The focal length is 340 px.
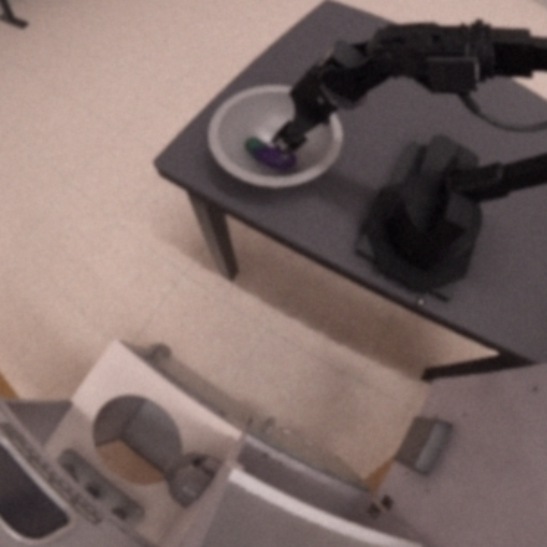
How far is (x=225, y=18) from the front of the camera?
1467 millimetres

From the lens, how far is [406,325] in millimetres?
984

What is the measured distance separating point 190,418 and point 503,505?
42.3 centimetres

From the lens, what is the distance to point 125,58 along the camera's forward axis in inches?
53.32

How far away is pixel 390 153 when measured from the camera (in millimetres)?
470

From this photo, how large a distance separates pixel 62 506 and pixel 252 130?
1.665 ft

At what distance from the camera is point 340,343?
0.97m

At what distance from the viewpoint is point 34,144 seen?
1.18 meters

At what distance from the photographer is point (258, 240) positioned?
1065mm

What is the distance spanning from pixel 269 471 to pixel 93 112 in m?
1.47

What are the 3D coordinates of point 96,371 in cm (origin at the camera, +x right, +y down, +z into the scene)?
(-28.6, 17.3, 49.7)

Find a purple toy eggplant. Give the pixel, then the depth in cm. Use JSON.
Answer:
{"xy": [283, 162], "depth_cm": 42.9}

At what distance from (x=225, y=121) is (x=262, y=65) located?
0.21m

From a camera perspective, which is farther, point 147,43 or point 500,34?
point 147,43

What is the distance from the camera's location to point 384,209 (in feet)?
1.36

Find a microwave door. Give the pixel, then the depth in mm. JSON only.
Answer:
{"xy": [61, 510], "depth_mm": 212}

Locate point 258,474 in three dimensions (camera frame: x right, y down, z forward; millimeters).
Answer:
(-29, 352, 524)

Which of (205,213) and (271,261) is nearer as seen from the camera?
(205,213)

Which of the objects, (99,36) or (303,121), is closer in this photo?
(303,121)
